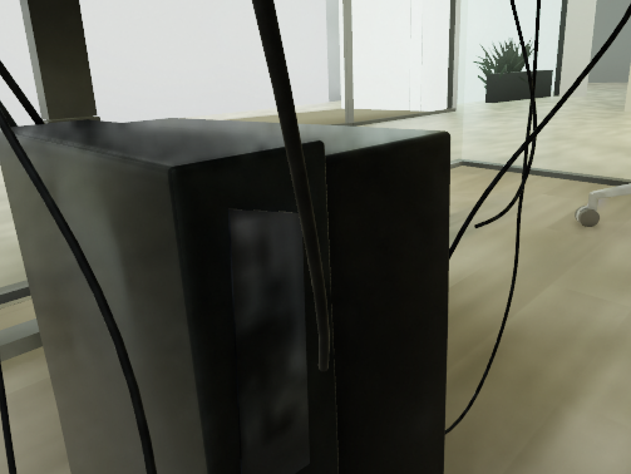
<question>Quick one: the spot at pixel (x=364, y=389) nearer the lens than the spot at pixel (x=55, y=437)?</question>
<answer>Yes.</answer>
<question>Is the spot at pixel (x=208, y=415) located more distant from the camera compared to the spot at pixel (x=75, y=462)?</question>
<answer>No.</answer>
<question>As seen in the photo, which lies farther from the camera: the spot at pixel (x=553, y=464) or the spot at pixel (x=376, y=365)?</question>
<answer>spot at pixel (x=553, y=464)</answer>
